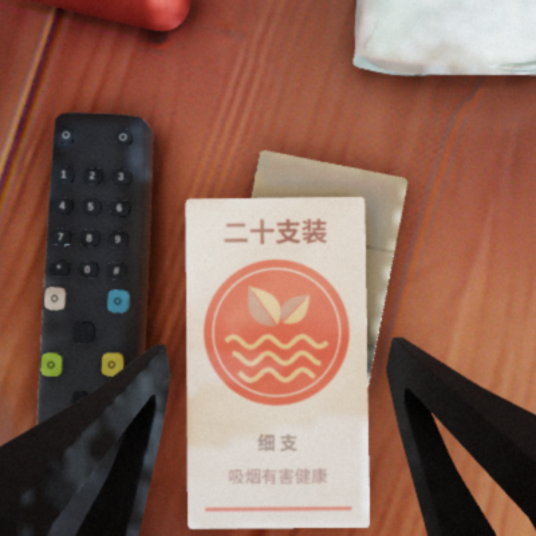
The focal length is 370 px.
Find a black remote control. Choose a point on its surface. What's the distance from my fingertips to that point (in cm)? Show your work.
Where the fingertips would meet: pixel (277, 357), depth ~ 11.4 cm
Black remote control: pixel (105, 193), depth ~ 13.4 cm
Ahead = object depth - fingertip depth = 13.4 - 11.4 = 2.0 cm
Right of the fingertips ~ -6.3 cm
Down from the fingertips ~ -5.5 cm
Distance = sqrt(ahead**2 + right**2 + down**2) = sqrt(2.0**2 + (-6.3)**2 + (-5.5)**2) = 8.6 cm
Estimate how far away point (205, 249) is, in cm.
11.2
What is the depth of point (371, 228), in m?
0.12
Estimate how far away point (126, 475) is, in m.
0.09
